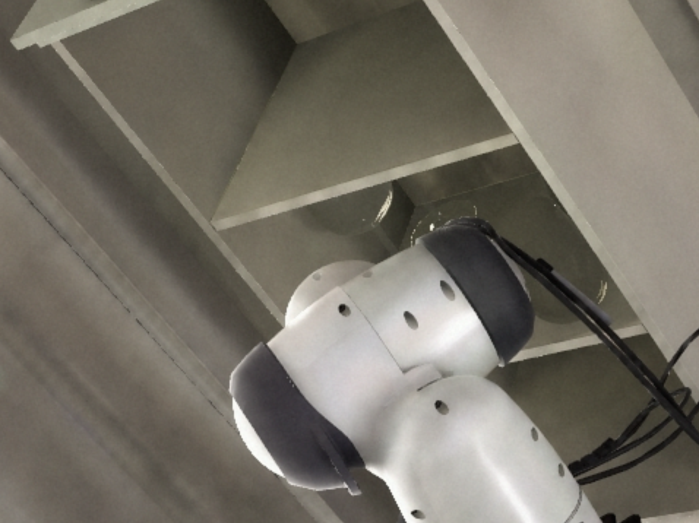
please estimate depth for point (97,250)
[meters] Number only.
1.85
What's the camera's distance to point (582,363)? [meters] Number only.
2.09
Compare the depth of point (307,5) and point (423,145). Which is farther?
point (307,5)
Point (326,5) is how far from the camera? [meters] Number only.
1.88
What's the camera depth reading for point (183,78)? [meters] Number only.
1.76
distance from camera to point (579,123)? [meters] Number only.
1.62
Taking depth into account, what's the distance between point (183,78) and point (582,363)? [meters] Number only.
0.63
